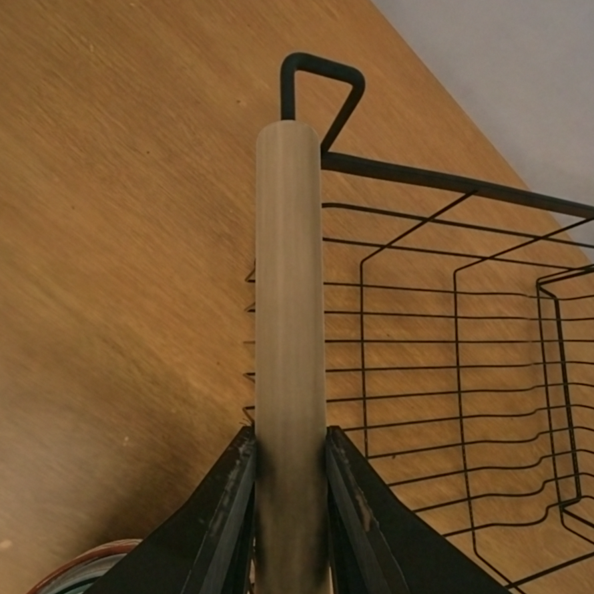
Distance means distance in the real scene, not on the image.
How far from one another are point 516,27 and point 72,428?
0.57 metres

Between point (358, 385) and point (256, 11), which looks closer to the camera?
point (358, 385)

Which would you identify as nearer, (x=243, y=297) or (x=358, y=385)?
(x=243, y=297)

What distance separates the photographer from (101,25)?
0.27m

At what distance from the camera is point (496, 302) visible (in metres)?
0.39

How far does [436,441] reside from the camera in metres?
0.33

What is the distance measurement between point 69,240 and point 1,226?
0.04m

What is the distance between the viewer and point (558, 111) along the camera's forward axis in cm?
36.9

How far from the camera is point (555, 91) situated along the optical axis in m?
0.36

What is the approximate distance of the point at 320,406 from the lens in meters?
0.08

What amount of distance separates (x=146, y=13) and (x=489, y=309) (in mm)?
479

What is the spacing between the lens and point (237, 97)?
1.008 ft

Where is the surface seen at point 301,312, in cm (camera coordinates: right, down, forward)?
(0.1, 0.4, 7.6)

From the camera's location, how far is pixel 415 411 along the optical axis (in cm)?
32.2

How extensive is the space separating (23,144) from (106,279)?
121mm

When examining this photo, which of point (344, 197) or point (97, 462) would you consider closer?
point (97, 462)

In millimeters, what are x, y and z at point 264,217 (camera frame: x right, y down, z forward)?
(-9, -21, 82)
